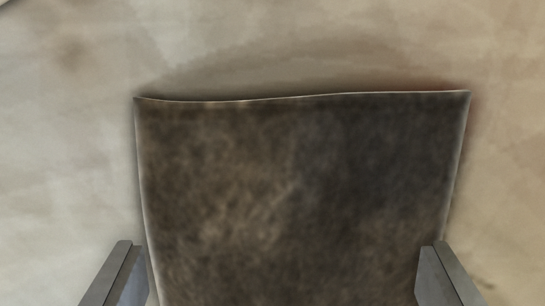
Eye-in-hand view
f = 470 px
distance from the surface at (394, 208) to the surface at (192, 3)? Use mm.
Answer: ~86 mm
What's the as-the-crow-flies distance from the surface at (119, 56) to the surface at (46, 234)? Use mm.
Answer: Straight line: 69 mm.
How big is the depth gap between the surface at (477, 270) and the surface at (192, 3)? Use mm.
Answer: That's about 41 mm.
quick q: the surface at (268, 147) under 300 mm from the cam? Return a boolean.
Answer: True
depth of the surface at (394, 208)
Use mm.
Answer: Around 146 mm.
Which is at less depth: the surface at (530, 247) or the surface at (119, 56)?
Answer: The surface at (119, 56) is the nearer one.
